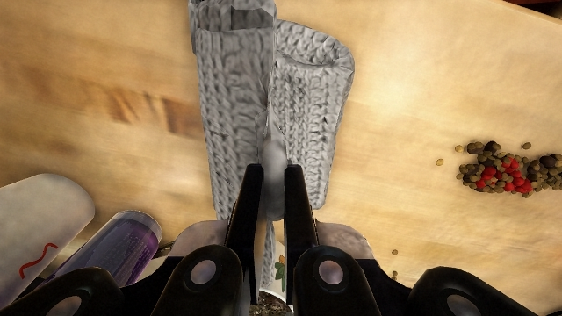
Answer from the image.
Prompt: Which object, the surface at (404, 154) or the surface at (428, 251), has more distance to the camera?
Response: the surface at (428, 251)

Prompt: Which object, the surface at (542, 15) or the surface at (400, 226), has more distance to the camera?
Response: the surface at (400, 226)

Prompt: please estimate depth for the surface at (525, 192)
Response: 17.6 cm

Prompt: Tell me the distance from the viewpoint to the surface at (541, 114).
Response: 15.4 cm

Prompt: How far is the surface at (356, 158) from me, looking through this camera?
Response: 16.9 cm

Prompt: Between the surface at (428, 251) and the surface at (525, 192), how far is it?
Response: 9.1 cm

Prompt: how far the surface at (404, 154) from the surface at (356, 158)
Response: 3.8 cm

